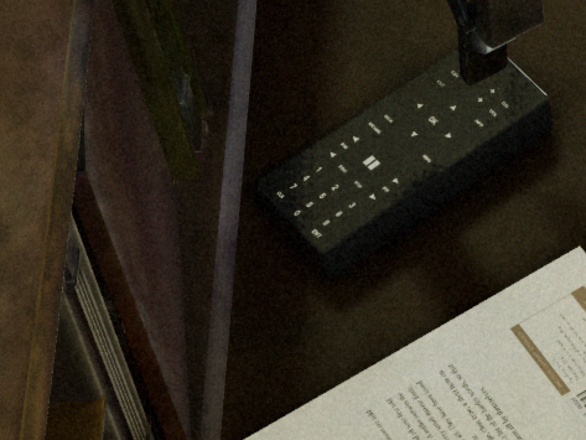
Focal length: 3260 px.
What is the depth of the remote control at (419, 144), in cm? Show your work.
Actual span ≈ 14.0 cm
Opposite edges: (287, 235), (525, 73)
Apparent span = √((525 - 287)² + (235 - 73)²) = 288 px
Distance = focal length · actual span / apparent span = 3260 · 14.0 / 288 = 158.5 cm
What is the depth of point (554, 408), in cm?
145.4
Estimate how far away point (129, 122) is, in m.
1.464
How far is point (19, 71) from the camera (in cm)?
132.4
